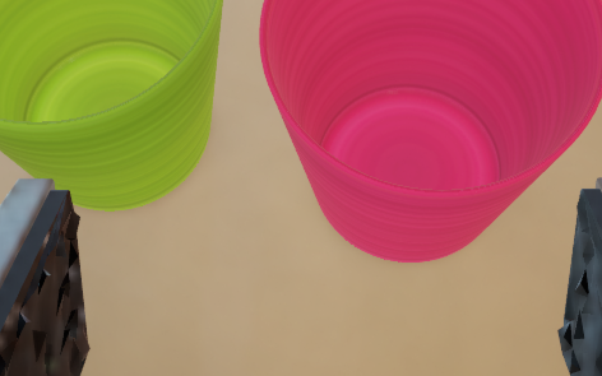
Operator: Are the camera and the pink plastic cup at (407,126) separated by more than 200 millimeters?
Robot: Yes
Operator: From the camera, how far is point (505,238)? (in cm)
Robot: ~30.1 centimeters
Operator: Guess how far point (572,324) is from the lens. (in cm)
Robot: ~12.5 centimeters
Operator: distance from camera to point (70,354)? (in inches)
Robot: ~4.8 inches
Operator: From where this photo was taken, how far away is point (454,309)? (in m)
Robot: ~0.294 meters
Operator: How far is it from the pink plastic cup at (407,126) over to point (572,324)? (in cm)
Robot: ~18.9 centimeters
